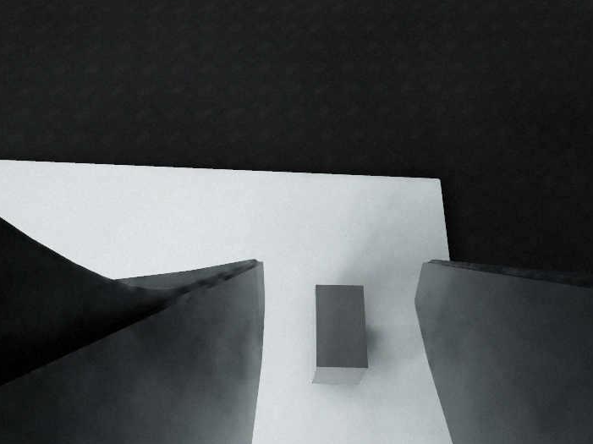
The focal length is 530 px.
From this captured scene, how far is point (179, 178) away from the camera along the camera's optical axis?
0.18m

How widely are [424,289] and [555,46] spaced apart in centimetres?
18.0

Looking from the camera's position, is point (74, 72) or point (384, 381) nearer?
point (384, 381)

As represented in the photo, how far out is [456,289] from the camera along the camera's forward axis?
0.08 metres

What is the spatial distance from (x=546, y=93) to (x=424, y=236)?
0.300ft

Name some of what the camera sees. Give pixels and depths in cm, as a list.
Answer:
- gray block [337, 360]: 12.7 cm

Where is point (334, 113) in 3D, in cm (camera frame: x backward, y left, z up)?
(-20.7, -1.5, 4.2)

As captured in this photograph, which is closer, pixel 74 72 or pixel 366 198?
pixel 366 198

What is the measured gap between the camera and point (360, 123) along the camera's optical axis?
8.06 inches

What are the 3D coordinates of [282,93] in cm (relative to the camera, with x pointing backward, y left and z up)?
(-21.2, 0.5, 5.1)

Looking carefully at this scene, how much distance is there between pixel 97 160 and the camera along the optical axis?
0.635ft

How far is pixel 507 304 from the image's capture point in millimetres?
63

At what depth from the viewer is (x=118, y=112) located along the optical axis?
0.673ft

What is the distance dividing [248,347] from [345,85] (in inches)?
6.29

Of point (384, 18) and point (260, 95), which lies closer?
point (260, 95)

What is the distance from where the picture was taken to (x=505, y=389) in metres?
0.06

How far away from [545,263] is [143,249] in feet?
0.43

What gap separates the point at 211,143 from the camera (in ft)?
0.65
